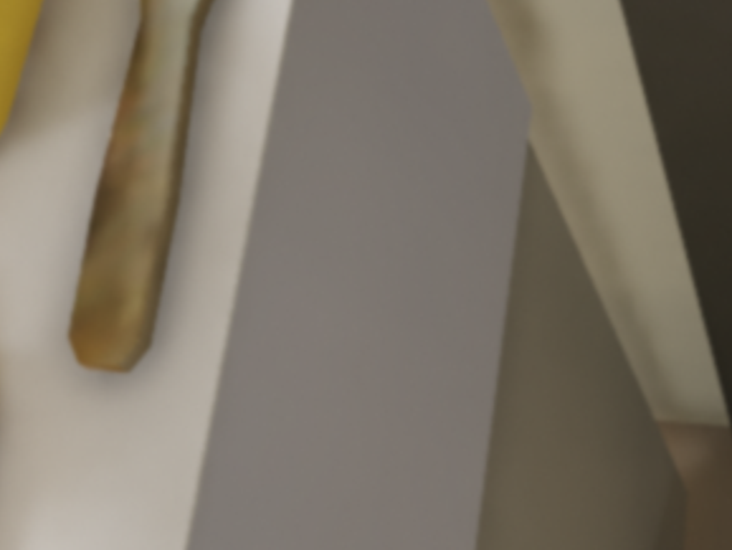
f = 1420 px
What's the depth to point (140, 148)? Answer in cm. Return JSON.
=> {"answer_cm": 32.4}
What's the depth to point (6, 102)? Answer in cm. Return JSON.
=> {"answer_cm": 34.5}
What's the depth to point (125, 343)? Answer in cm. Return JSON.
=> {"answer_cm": 30.9}
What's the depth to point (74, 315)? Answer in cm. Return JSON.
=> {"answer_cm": 31.5}
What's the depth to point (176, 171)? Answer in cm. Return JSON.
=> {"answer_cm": 32.3}
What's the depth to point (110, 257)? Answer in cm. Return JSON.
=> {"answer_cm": 31.7}
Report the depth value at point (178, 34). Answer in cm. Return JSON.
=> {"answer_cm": 33.2}
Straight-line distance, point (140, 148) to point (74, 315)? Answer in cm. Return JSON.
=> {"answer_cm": 4.1}
